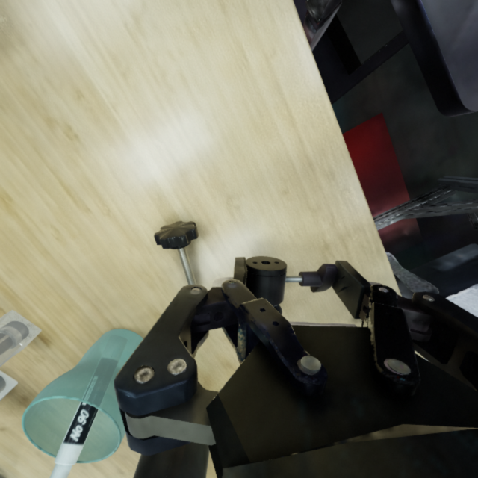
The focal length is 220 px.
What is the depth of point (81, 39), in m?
0.164
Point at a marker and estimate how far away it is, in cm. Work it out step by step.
Position in the image: (63, 458)
Endpoints: (63, 438), (82, 447)
Size in pixels = sqrt((82 - 63)**2 + (447 - 438)**2) = 21 px
Actual size ~ 1.7 cm
Depth = focal length * actual size / size in pixels = 220 * 1.7 / 21 = 17.8 cm
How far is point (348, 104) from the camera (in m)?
0.867
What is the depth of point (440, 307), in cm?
10.2
